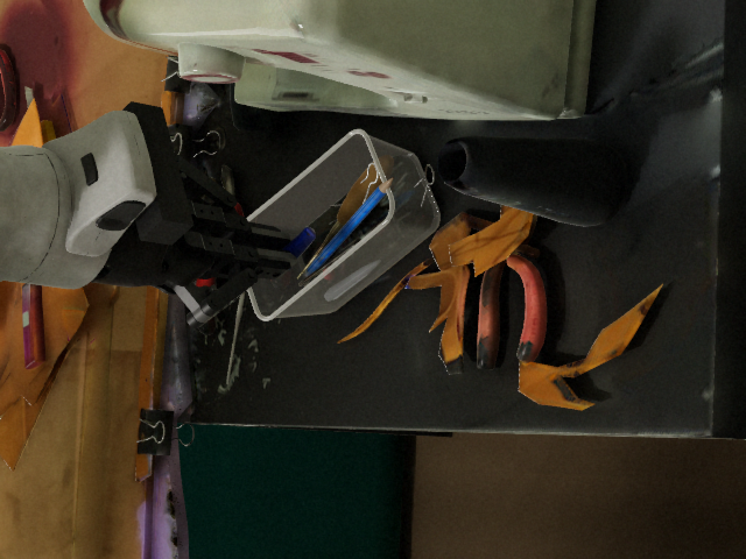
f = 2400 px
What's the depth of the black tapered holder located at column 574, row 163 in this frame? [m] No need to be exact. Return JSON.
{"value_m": 1.5}
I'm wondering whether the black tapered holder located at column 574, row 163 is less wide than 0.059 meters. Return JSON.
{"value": true}
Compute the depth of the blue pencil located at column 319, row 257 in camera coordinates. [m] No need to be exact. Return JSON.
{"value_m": 1.7}
